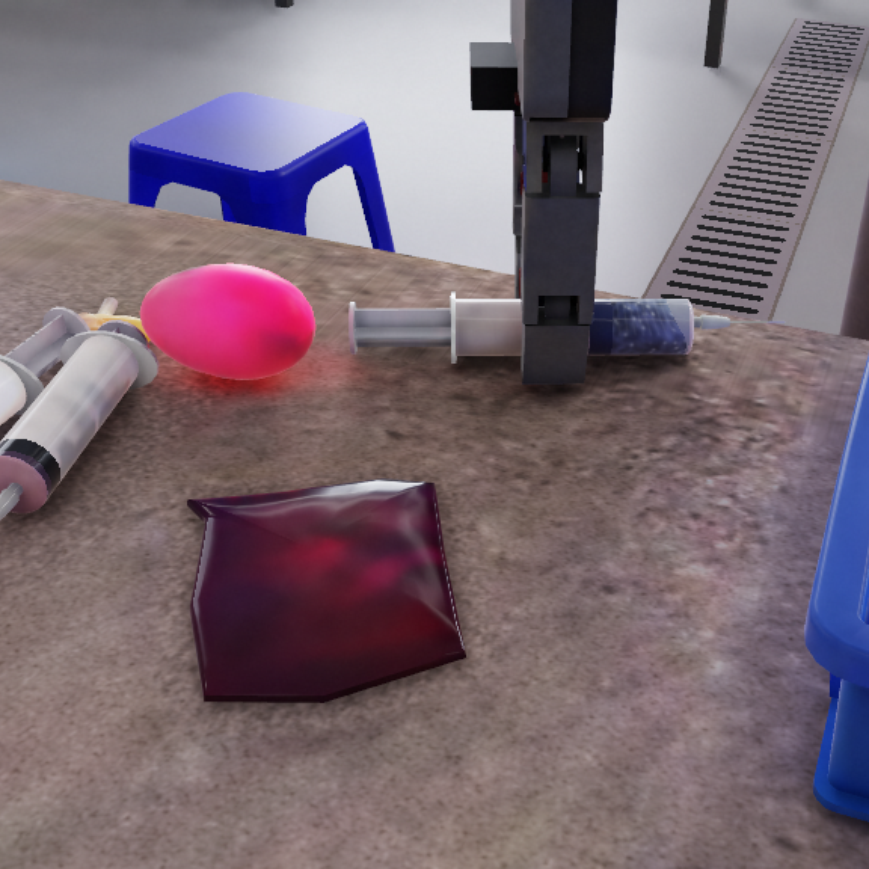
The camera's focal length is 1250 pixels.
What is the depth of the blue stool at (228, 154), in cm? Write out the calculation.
Physical size ~ 35.4 cm
Edge pixels: (133, 137), (380, 183)
Size in pixels = sqrt((380 - 133)**2 + (183 - 137)**2) = 251 px
Depth = focal length * physical size / size in pixels = 1250 * 35.4 / 251 = 176.3 cm
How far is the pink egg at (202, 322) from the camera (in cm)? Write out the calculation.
Physical size ~ 9.3 cm
Edge pixels: (142, 322), (314, 322)
Size in pixels = 314 - 142 = 172 px
Depth = focal length * physical size / size in pixels = 1250 * 9.3 / 172 = 67.6 cm
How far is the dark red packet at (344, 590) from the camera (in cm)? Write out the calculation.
Physical size ~ 11.2 cm
Edge pixels: (190, 608), (450, 579)
Size in pixels = sqrt((450 - 190)**2 + (608 - 579)**2) = 262 px
Depth = focal length * physical size / size in pixels = 1250 * 11.2 / 262 = 53.4 cm
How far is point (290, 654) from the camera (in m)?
0.510
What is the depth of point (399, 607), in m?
0.534
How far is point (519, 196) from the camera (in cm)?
71.3
